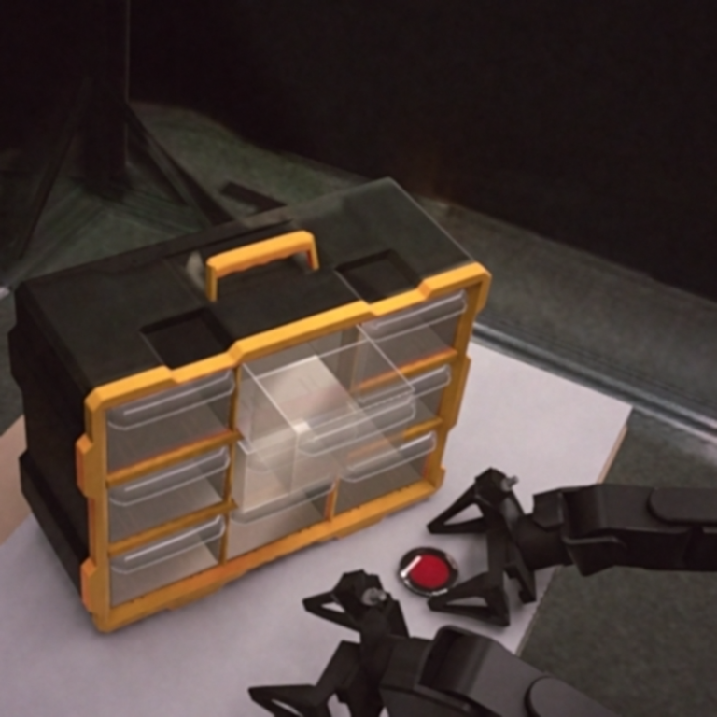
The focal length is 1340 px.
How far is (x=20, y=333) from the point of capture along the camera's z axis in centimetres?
115.6

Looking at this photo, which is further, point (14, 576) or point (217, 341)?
point (14, 576)

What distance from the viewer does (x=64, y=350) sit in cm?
108.3

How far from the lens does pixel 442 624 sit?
1.312 metres

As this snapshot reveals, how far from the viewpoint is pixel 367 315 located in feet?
3.807

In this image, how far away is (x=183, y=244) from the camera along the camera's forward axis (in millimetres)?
1196

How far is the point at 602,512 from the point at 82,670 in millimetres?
508

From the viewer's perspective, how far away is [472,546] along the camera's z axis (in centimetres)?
138.9

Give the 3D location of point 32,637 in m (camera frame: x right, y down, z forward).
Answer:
(-0.304, 0.260, 1.248)

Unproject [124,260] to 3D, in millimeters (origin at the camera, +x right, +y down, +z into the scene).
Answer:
(-205, -86, 1171)

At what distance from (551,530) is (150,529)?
38.1cm

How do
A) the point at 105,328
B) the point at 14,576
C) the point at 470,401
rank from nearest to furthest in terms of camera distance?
the point at 105,328 < the point at 14,576 < the point at 470,401

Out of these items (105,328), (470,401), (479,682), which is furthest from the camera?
(470,401)

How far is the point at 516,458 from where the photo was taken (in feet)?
4.884

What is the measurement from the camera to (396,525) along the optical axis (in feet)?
4.588

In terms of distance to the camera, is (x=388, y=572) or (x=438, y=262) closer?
(x=438, y=262)

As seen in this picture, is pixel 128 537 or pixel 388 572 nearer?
pixel 128 537

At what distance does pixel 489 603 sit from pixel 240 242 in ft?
1.380

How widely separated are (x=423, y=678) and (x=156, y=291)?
0.392 m

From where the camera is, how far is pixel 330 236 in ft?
4.031

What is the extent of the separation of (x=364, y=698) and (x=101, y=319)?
0.378 meters

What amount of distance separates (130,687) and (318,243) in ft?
1.444

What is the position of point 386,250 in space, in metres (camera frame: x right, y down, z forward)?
(0.026, -0.099, 1.224)
